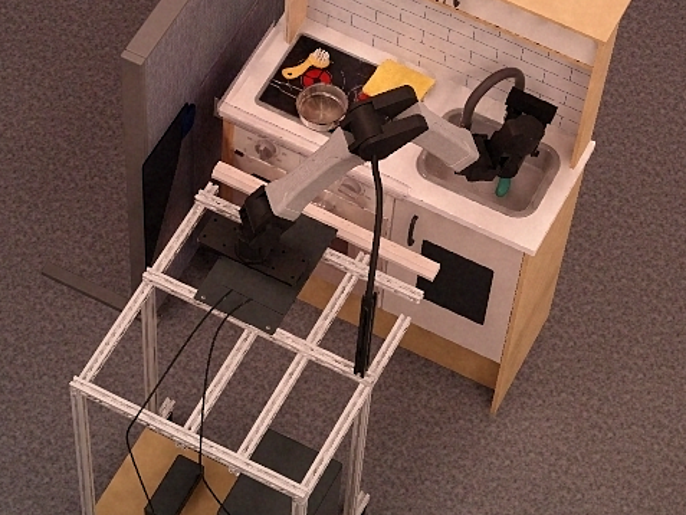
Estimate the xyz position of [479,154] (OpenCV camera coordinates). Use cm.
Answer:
(24.1, -18.1, 406.6)

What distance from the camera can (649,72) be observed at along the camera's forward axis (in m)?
5.265

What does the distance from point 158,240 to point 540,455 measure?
89.2 centimetres

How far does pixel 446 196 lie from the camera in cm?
427.5

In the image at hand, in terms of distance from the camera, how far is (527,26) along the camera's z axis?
4084mm

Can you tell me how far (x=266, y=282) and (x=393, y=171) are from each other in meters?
0.345

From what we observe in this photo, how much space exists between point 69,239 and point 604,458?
1.227 m

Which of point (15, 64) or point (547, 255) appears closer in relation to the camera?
point (547, 255)

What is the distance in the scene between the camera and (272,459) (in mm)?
4287

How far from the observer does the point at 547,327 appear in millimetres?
4884

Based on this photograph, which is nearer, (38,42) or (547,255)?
(547,255)

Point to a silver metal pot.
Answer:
(314, 99)

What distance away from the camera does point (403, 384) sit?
479.0 cm

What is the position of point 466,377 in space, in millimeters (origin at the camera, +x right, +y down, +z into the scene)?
(258, 250, 4807)

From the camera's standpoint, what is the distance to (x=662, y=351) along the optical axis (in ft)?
15.964

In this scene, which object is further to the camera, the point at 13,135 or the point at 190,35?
the point at 13,135

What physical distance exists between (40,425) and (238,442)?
402 mm

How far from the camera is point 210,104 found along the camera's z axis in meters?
4.579
